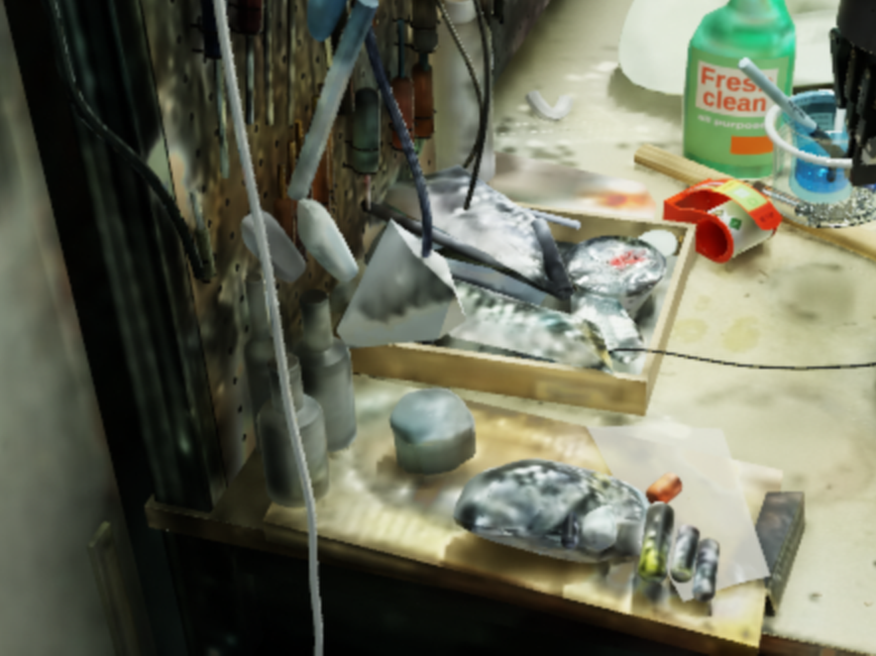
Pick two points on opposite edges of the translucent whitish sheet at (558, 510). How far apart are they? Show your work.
Physical span ≈ 19.5 cm
Endpoints: (454, 507), (750, 516)
Span in the image = √((750 - 454)² + (516 - 507)²) = 296 px
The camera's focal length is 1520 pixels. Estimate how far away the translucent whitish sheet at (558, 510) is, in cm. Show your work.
Depth = focal length · physical span / span in the image = 1520 · 19.5 / 296 = 100.1 cm
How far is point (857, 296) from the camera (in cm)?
122.6
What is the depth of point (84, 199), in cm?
97.6
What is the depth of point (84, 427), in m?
1.022
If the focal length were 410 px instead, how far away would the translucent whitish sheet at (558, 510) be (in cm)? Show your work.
Depth = focal length · physical span / span in the image = 410 · 19.5 / 296 = 27.0 cm
